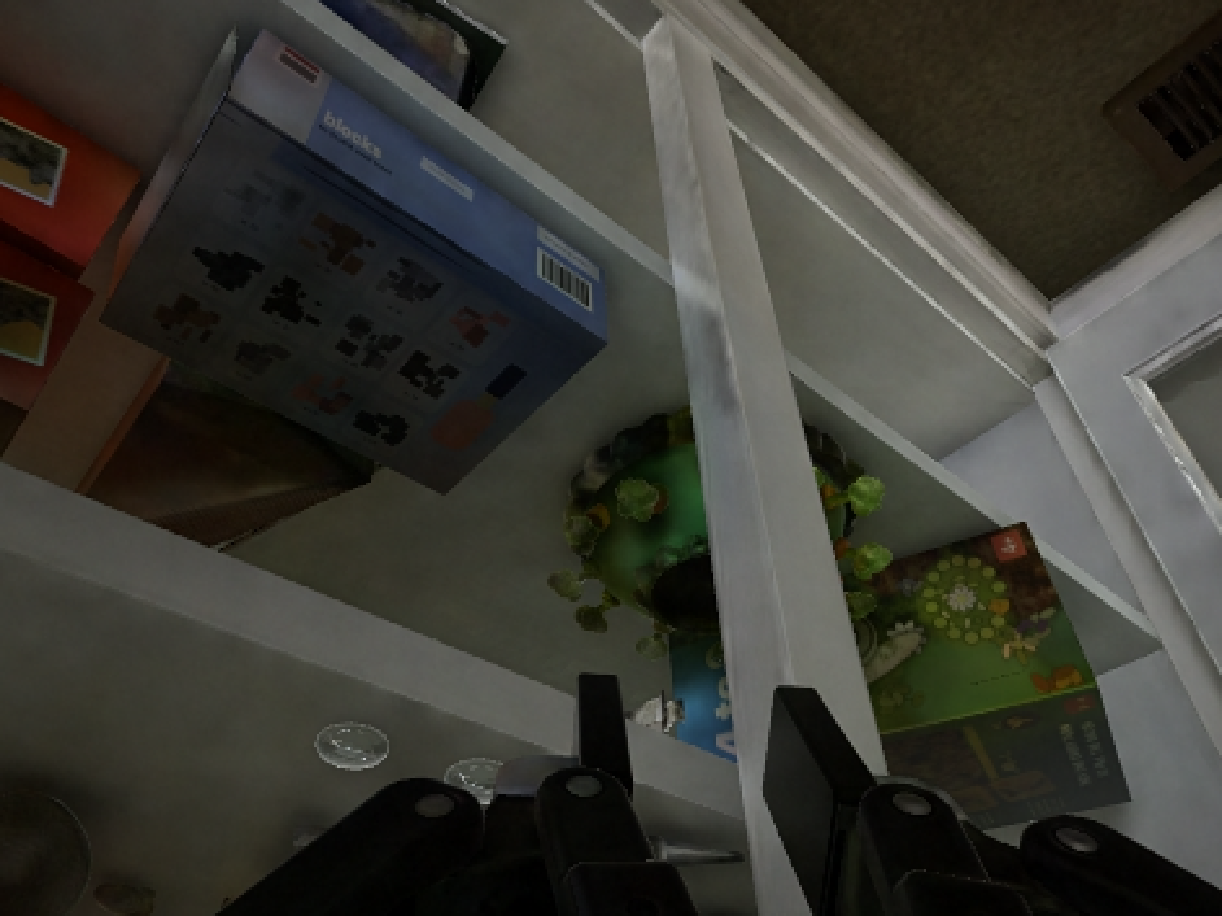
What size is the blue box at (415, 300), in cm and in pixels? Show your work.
Actual size ~ 19.9 cm
Endpoints: (160, 164), (566, 381)
Apparent size = sqrt((566 - 160)**2 + (381 - 164)**2) = 460 px
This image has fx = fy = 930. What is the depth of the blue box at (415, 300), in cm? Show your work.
Depth = focal length * actual size / apparent size = 930 * 19.9 / 460 = 40.2 cm
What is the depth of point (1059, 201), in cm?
90.3
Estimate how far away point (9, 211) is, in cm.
37.4
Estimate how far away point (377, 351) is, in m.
0.440
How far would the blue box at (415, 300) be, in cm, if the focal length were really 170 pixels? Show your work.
Depth = focal length * actual size / apparent size = 170 * 19.9 / 460 = 7.4 cm
